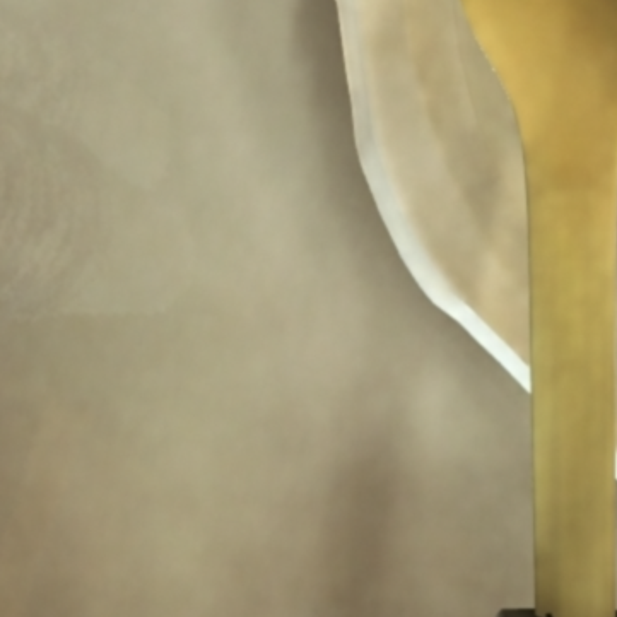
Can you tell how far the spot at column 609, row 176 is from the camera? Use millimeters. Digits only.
175
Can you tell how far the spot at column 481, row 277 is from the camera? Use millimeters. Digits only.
226
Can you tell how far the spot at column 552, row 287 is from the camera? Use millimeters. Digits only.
171
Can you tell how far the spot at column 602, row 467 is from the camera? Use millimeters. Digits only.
165
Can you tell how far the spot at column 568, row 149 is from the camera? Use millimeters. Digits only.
178
